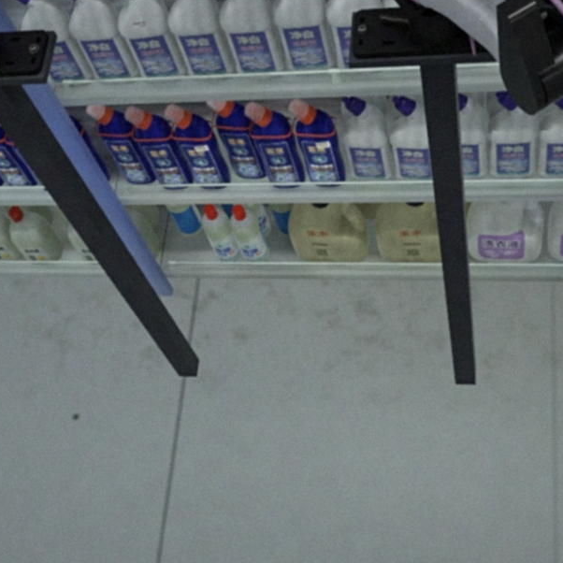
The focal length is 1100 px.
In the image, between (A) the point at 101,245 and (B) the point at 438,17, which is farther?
(A) the point at 101,245

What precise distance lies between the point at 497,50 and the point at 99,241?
37.96 inches

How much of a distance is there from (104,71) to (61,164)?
24.1 centimetres

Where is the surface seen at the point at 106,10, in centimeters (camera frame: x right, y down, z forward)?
(-28.1, -43.5, 174.5)

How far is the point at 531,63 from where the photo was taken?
1.047 m

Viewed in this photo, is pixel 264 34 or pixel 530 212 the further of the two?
pixel 530 212

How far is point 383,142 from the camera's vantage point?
200.4cm

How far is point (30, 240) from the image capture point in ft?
8.156

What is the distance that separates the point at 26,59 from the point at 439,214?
0.672 m

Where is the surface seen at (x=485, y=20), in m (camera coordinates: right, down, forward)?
(0.208, -0.266, 1.133)

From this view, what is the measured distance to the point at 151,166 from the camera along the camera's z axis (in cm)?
215.0

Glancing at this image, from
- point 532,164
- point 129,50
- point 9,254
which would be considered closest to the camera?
point 129,50

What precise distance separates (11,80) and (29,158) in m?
0.231

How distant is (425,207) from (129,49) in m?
0.708

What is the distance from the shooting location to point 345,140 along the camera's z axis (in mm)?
2014

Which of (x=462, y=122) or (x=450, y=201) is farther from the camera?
(x=462, y=122)

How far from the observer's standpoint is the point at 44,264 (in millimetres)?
2583

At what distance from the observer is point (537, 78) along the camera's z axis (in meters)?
1.056

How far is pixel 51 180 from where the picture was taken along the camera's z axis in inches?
68.16

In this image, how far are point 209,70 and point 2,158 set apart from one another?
22.00 inches

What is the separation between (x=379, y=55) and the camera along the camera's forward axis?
1357 millimetres

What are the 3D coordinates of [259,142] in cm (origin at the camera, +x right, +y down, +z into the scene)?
(-4.1, -25.6, 202.2)

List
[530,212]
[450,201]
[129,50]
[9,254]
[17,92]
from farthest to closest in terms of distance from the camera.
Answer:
[9,254], [530,212], [129,50], [450,201], [17,92]
